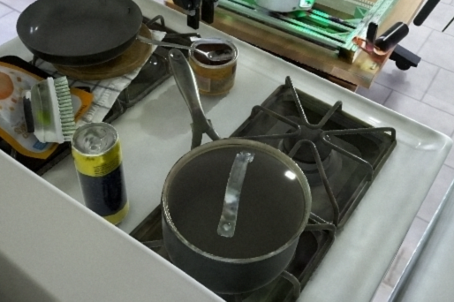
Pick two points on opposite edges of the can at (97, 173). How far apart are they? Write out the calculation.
Real span ≈ 5.7 cm
Opposite edges: (77, 177), (124, 170)
Apparent span = √((124 - 77)² + (177 - 170)²) = 48 px
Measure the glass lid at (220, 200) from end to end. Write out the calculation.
Real span ≈ 16.7 cm
Opposite edges: (162, 200), (311, 200)
Apparent span = 311 - 162 = 149 px
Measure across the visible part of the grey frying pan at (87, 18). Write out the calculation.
Real span ≈ 20.5 cm
Opposite edges: (20, 38), (142, 16)
Apparent span = √((142 - 20)² + (38 - 16)²) = 124 px
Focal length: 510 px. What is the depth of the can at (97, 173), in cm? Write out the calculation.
Distance = focal length · real span / apparent span = 510 · 5.7 / 48 = 60.6 cm
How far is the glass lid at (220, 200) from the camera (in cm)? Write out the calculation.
Distance = focal length · real span / apparent span = 510 · 16.7 / 149 = 57.2 cm
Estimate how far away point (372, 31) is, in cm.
119.9
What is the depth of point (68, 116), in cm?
73.5
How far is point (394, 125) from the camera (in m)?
0.86
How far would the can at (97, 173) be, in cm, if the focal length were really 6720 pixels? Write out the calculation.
Distance = focal length · real span / apparent span = 6720 · 5.7 / 48 = 798.0 cm
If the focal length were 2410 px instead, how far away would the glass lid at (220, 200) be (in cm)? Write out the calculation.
Distance = focal length · real span / apparent span = 2410 · 16.7 / 149 = 270.1 cm
